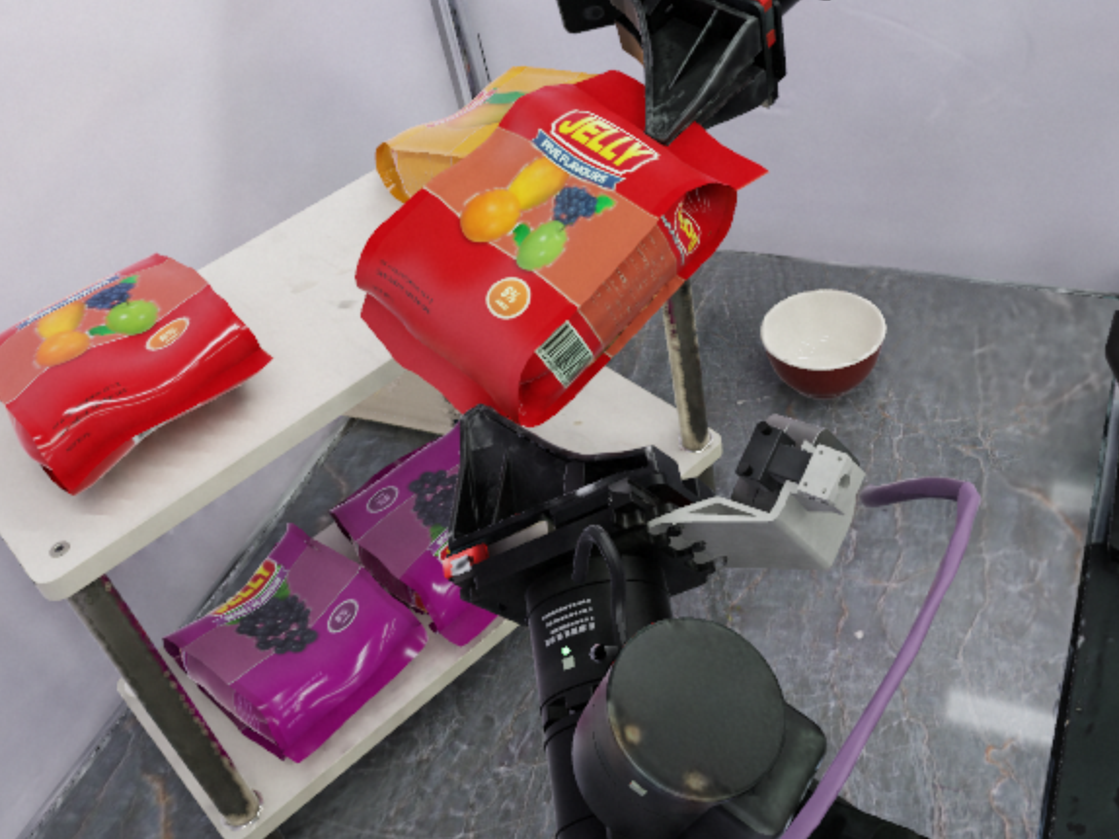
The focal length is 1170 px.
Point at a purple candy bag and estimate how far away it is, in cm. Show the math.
Pixel: (264, 674)
Edge pixels: (221, 709), (368, 573)
Apparent size = √((368 - 221)² + (709 - 573)²) = 200 px
Actual size ≈ 14.2 cm
Depth = focal length × actual size / apparent size = 1170 × 14.2 / 200 = 83.1 cm
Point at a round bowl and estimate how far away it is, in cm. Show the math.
Pixel: (813, 340)
Edge pixels: (762, 344), (883, 344)
Apparent size = 883 - 762 = 121 px
Actual size ≈ 11.0 cm
Depth = focal length × actual size / apparent size = 1170 × 11.0 / 121 = 106.4 cm
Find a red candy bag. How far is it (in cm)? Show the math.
Pixel: (550, 299)
Edge pixels: (416, 374), (647, 136)
Apparent size = √((647 - 416)² + (374 - 136)²) = 332 px
Actual size ≈ 16.1 cm
Depth = focal length × actual size / apparent size = 1170 × 16.1 / 332 = 56.7 cm
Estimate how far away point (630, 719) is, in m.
0.346
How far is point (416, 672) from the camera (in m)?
0.886
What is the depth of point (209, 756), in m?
0.763
